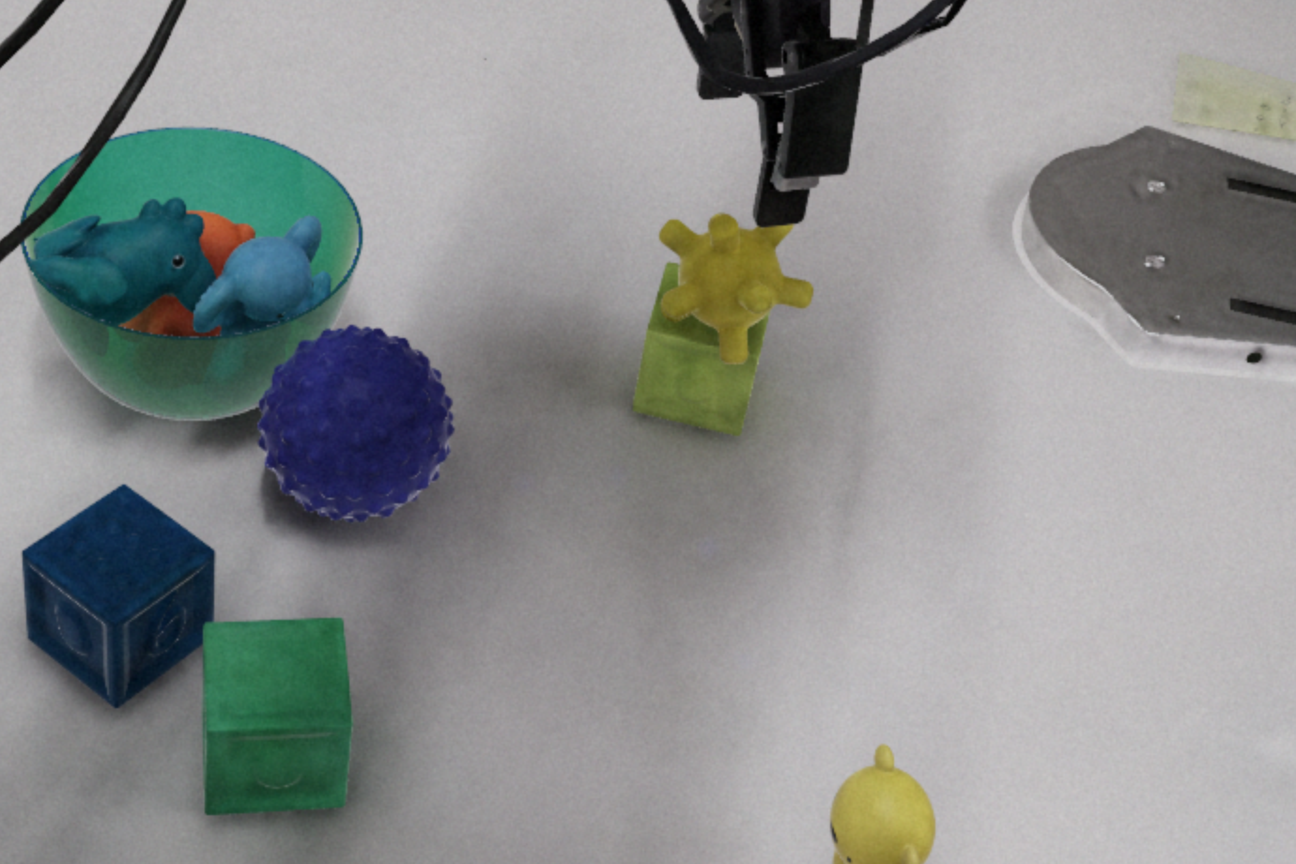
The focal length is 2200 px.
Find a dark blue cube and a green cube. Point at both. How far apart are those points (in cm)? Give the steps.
Dark blue cube: pixel (91, 605), depth ≈ 86.2 cm
Green cube: pixel (271, 740), depth ≈ 83.9 cm
Difference across the image ≈ 8.9 cm
Depth difference = 86.2 - 83.9 = 2.3 cm
Straight-line distance = sqrt(difference across the image^2 + depth difference^2) = sqrt(8.9^2 + 2.3^2) = 9.2 cm
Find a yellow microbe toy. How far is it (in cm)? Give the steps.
Position in the image: (712, 290)
Opposite edges: (670, 289), (813, 286)
Apparent span = sqrt((813 - 670)^2 + (289 - 286)^2) = 143 px
Real span ≈ 6.8 cm
Depth = focal length * real span / apparent span = 2200 * 6.8 / 143 = 104.6 cm
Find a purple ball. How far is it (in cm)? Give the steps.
Position in the image: (337, 389)
Opposite edges: (317, 513), (393, 336)
Apparent span = sqrt((393 - 317)^2 + (513 - 336)^2) = 193 px
Real span ≈ 8.4 cm
Depth = focal length * real span / apparent span = 2200 * 8.4 / 193 = 95.8 cm
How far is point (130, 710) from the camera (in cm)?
89.3
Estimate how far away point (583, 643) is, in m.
0.955
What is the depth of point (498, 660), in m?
0.941
